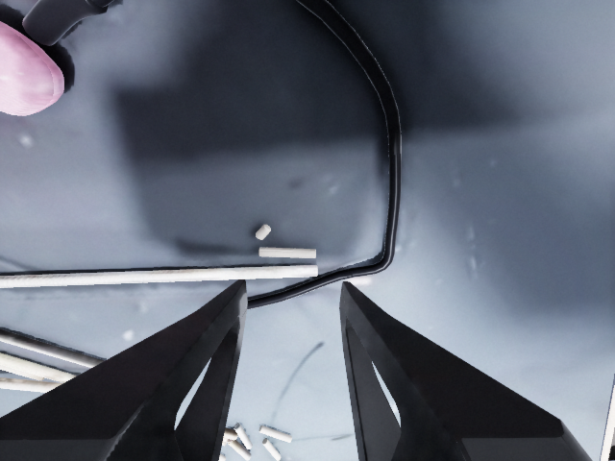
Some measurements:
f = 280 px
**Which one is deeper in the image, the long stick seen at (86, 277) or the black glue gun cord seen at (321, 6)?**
The long stick.

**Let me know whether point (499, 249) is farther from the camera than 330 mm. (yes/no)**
No.

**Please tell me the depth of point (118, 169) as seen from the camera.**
117 mm.

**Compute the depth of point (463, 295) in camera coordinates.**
156 mm.

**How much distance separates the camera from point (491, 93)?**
108 mm.

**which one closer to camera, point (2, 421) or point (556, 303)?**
Point (2, 421).

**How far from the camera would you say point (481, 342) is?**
175 mm.

